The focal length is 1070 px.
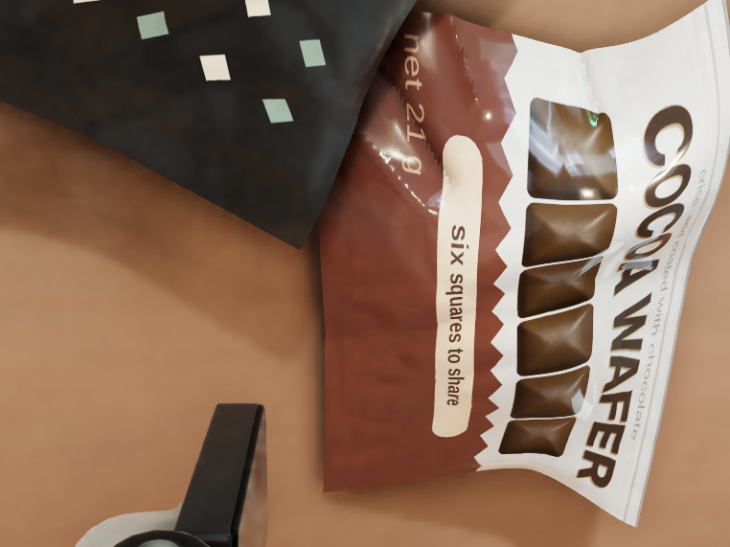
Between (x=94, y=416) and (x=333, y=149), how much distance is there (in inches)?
2.95

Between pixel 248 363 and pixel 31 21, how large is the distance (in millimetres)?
83

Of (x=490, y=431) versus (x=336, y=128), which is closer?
(x=336, y=128)

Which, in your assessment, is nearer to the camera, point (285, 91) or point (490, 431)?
point (285, 91)

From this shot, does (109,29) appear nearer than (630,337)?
Yes

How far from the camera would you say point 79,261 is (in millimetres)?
202

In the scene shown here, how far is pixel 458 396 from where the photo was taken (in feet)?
0.66

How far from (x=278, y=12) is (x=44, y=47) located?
3.6 cm

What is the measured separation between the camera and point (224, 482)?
12.9 cm

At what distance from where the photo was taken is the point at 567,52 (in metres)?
0.20

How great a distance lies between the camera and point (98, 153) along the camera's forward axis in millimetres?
197

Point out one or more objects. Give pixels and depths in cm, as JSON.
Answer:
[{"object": "snack packet", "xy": [473, 285], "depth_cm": 19.0}]

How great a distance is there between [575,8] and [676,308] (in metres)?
0.06

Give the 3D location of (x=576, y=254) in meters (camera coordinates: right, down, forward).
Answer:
(0.036, -0.003, 0.183)

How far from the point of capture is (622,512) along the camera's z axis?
0.704ft

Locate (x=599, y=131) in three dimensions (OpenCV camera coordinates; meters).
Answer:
(0.042, -0.025, 0.189)

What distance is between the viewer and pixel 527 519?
0.25 metres

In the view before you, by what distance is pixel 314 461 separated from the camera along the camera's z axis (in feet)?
0.75
